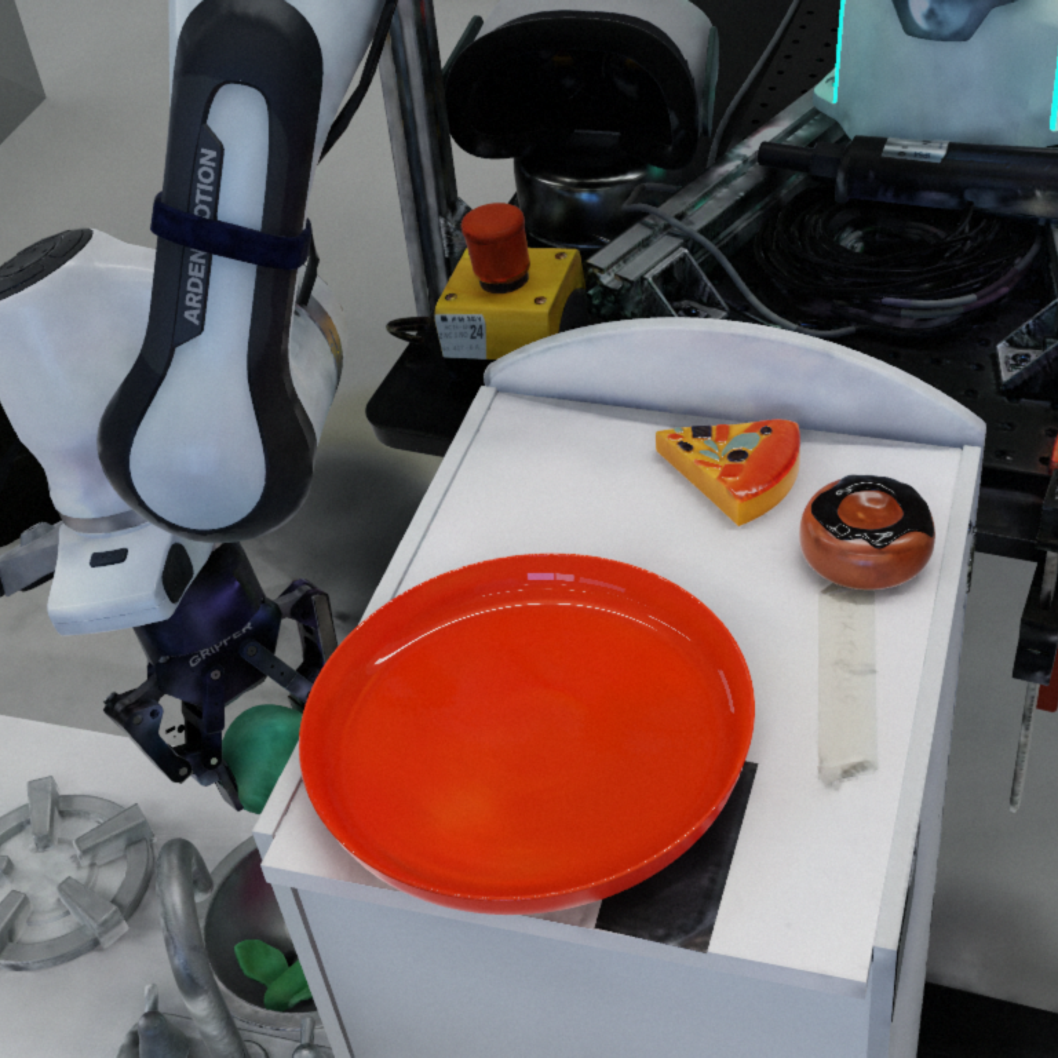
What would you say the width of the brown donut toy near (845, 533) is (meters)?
0.060 m
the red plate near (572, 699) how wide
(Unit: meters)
0.184 m
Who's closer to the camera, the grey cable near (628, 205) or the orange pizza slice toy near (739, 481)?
the orange pizza slice toy
